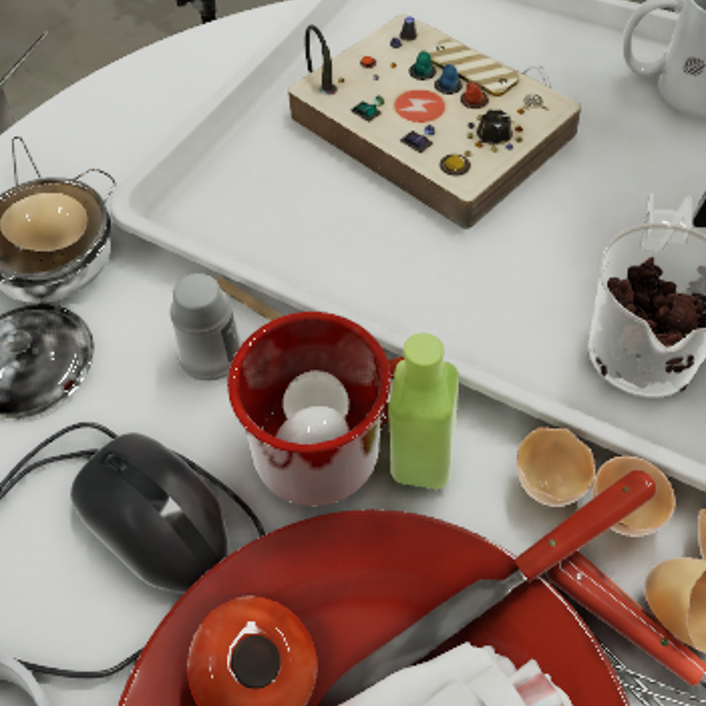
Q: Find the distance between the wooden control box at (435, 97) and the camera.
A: 713 millimeters
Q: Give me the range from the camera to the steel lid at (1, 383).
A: 593 millimeters
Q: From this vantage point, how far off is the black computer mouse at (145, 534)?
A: 506 millimeters
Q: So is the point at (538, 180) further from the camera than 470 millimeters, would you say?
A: Yes
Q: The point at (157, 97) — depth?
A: 771 millimeters
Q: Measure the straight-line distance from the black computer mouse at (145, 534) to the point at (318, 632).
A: 107 millimeters
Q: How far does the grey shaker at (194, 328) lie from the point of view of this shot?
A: 563 millimeters
